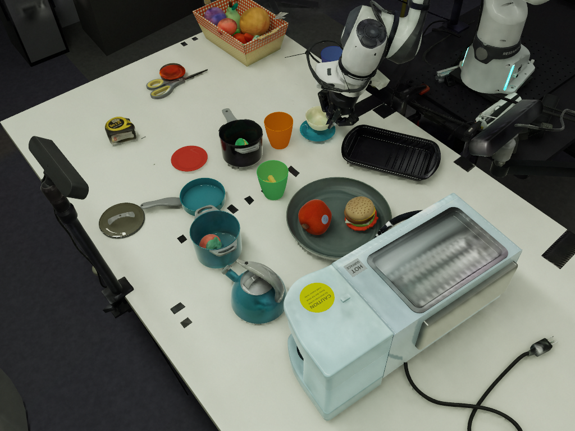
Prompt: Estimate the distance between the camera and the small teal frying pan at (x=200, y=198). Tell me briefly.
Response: 4.7 ft, roughly.

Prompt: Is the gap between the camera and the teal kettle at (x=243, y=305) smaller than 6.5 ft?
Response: Yes

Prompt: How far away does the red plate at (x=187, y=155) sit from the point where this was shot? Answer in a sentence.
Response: The red plate at (x=187, y=155) sits about 5.1 ft away.

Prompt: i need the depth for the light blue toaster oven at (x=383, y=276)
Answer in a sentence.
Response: The depth is 3.4 ft.

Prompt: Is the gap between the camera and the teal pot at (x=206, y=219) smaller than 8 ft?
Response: Yes

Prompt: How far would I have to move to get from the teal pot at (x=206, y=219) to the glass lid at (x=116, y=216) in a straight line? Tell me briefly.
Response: Straight line: 0.8 ft.

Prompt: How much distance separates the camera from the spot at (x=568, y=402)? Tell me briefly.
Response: Somewhere near 3.6 ft.

